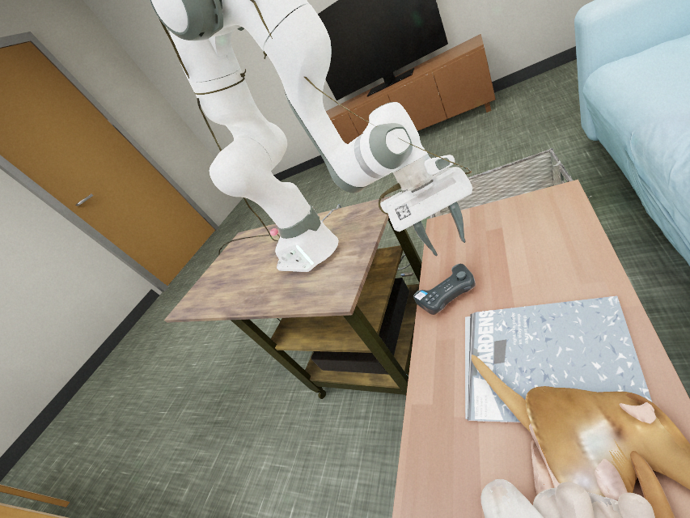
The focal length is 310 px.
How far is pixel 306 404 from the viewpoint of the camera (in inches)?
54.00

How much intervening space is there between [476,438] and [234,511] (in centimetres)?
111.8

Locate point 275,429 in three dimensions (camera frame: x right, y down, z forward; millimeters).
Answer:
(-291, 730, 1366)

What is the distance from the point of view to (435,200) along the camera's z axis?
0.697 m

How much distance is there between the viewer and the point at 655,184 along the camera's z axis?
87.3cm

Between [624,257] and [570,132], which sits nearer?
[624,257]

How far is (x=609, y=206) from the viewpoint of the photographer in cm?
126.5

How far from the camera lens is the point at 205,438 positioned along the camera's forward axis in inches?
60.75

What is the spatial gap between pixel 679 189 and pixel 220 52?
1.152m

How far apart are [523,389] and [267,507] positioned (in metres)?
1.073

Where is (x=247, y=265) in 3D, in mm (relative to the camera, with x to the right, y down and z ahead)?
(-360, 23, 1215)

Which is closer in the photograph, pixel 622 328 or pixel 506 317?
pixel 622 328

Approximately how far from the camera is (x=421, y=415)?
1.970 ft

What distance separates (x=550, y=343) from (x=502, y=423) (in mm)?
177

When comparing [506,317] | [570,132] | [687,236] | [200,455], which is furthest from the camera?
[570,132]

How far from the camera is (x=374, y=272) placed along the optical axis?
1.164 meters

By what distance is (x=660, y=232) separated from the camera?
1.070 metres
